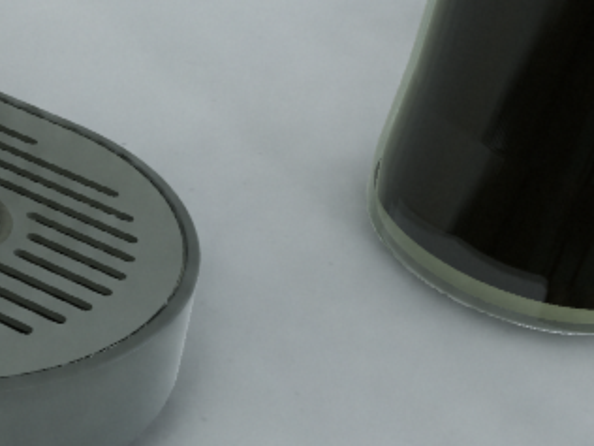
Give me the depth of point 134,281.
a: 22.1 centimetres b: 12.2 centimetres
a
which is deeper point 138,74 or the dark jar located at 547,8
a: the dark jar located at 547,8 b: point 138,74
b
How far off is point 132,403 from the dark jar located at 547,8?
a: 26.8 centimetres b: 57.3 centimetres c: 12.5 centimetres
c
Estimate how far from the lens point 433,386 is.
a: 14.5 centimetres b: 26.4 centimetres
b
In this image, which is closer: point 218,27 or point 230,162?
a: point 218,27 b: point 230,162
b
Is point 12,100 nearer the camera than point 132,403, or is it the reverse?
a: point 132,403 b: point 12,100
a
Determine the distance from point 218,27 to point 134,281.
a: 21.0 centimetres b: 32.1 centimetres
a
